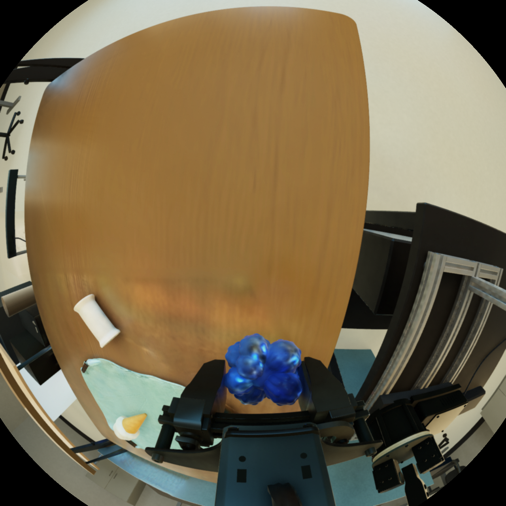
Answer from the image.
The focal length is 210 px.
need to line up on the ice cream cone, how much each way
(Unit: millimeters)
189 millimeters to the left and 213 millimeters down
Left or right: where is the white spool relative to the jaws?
left
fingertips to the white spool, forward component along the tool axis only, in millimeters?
45 millimeters
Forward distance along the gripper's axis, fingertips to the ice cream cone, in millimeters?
29 millimeters
